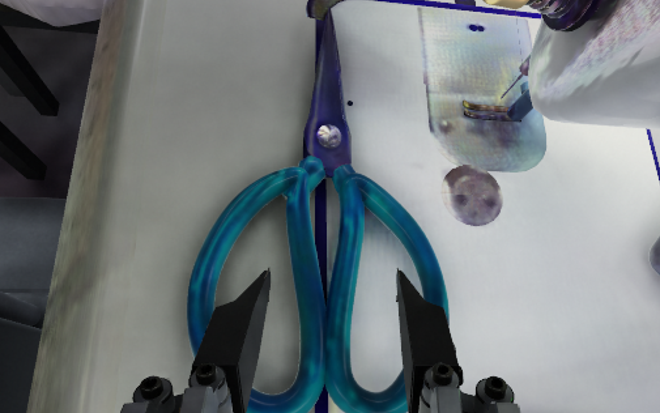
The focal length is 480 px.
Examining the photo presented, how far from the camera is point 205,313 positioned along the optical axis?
18.8 centimetres

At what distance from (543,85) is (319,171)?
0.102 metres

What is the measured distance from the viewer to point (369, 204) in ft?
0.706

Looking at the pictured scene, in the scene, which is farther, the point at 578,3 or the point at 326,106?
the point at 326,106

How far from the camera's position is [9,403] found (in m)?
0.470

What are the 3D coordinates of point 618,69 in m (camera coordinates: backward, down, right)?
(-0.115, -0.034, 0.071)

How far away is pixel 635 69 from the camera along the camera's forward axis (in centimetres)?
11.1

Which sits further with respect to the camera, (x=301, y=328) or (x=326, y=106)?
(x=326, y=106)

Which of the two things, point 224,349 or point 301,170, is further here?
point 301,170

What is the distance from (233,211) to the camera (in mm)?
202

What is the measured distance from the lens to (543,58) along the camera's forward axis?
0.476 ft

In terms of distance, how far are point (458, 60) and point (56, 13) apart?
1.499 feet

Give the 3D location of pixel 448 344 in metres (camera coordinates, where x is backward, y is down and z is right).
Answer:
(-0.136, 0.040, 0.034)

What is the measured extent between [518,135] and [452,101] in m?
0.039

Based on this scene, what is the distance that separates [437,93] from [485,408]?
17.5 centimetres

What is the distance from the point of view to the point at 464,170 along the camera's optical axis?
9.36 inches

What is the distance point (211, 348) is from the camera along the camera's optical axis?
0.137 metres
